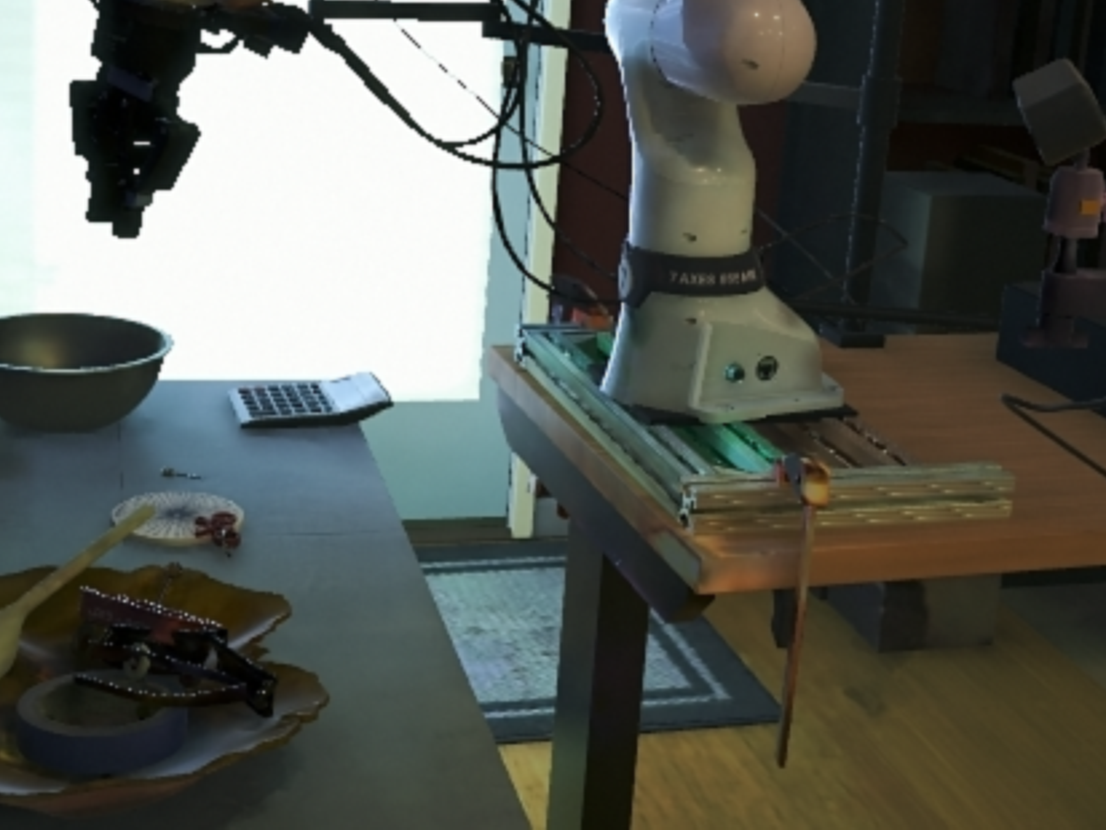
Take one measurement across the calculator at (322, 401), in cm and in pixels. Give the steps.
Physical size ≈ 14.7 cm
Opposite edges: (233, 414), (388, 393)
Apparent size = √((388 - 233)² + (414 - 393)²) = 156 px
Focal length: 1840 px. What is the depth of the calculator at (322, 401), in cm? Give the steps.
Distance from the camera = focal length · physical size / apparent size = 1840 · 14.7 / 156 = 173.4 cm
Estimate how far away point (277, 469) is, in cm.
161.1
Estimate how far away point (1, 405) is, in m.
1.618
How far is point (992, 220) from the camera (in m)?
2.995
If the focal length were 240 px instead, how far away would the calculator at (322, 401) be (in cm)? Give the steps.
Distance from the camera = focal length · physical size / apparent size = 240 · 14.7 / 156 = 22.6 cm
